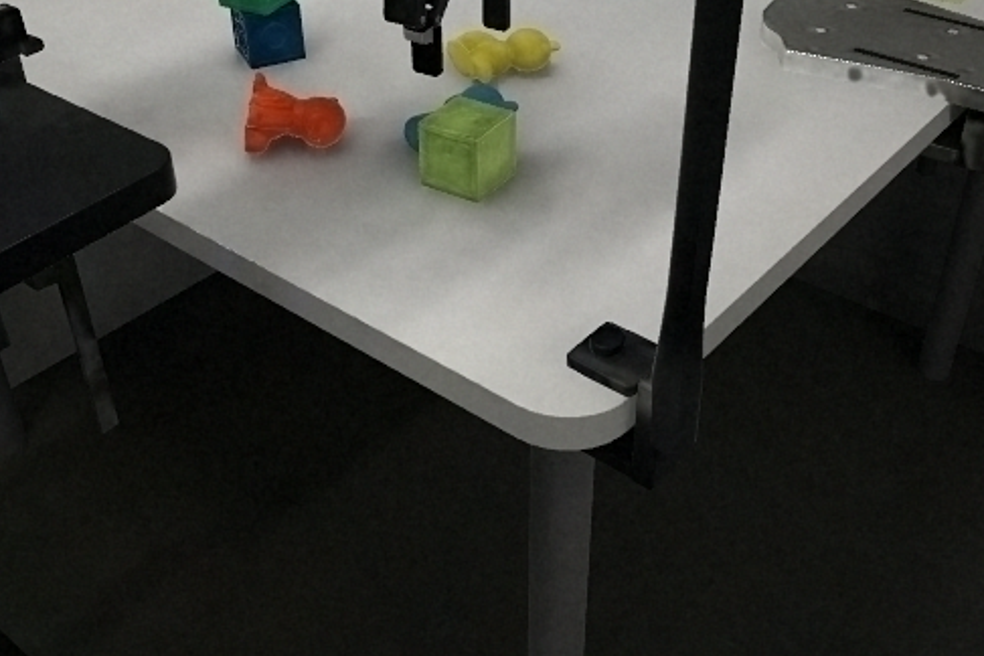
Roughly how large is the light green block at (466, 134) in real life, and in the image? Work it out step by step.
Physical size: about 8.3 cm
Edges: (466, 97), (466, 199)
Size in pixels = 199 - 97 = 102 px
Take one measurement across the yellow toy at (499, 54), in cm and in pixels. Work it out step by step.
Physical size: about 9.3 cm
Edges: (449, 57), (550, 53)
Size in pixels = sqrt((550 - 449)^2 + (57 - 53)^2) = 101 px
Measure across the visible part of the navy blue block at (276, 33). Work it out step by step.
Physical size: about 6.7 cm
Edges: (235, 40), (303, 29)
Size in pixels = sqrt((303 - 235)^2 + (40 - 29)^2) = 69 px
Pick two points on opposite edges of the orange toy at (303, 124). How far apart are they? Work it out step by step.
Physical size: about 7.8 cm
Edges: (247, 111), (341, 133)
Size in pixels = sqrt((341 - 247)^2 + (133 - 111)^2) = 97 px
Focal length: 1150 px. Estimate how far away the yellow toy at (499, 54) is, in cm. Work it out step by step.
Depth = focal length * physical size / size in pixels = 1150 * 9.3 / 101 = 105.9 cm
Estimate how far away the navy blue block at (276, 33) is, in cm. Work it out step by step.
Depth = focal length * physical size / size in pixels = 1150 * 6.7 / 69 = 111.7 cm
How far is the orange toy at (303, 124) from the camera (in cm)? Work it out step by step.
Depth = focal length * physical size / size in pixels = 1150 * 7.8 / 97 = 92.5 cm
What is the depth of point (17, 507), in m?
1.638
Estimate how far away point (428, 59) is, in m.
0.798
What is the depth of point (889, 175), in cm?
93.1
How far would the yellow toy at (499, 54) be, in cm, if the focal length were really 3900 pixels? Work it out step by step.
Depth = focal length * physical size / size in pixels = 3900 * 9.3 / 101 = 359.1 cm
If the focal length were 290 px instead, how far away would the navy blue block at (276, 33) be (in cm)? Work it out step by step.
Depth = focal length * physical size / size in pixels = 290 * 6.7 / 69 = 28.2 cm
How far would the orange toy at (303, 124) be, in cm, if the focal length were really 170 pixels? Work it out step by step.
Depth = focal length * physical size / size in pixels = 170 * 7.8 / 97 = 13.7 cm
